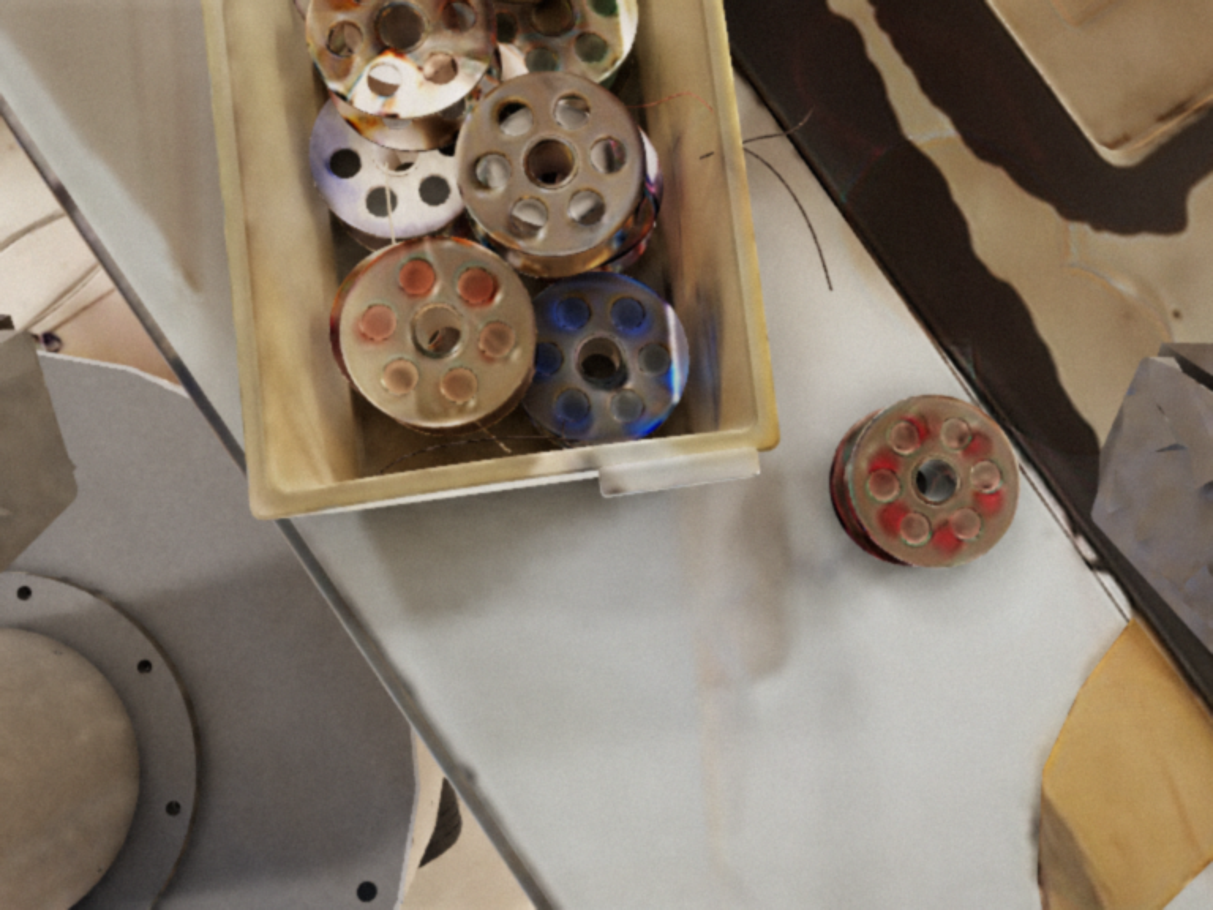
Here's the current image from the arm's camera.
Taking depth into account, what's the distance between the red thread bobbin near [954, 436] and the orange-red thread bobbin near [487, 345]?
0.072m.
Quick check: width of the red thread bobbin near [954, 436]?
0.028m.
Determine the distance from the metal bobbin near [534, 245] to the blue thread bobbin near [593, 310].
0.015m.
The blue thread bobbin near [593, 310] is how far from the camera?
0.130m.
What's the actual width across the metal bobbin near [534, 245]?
0.026m.
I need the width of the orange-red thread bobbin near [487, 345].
0.026m.
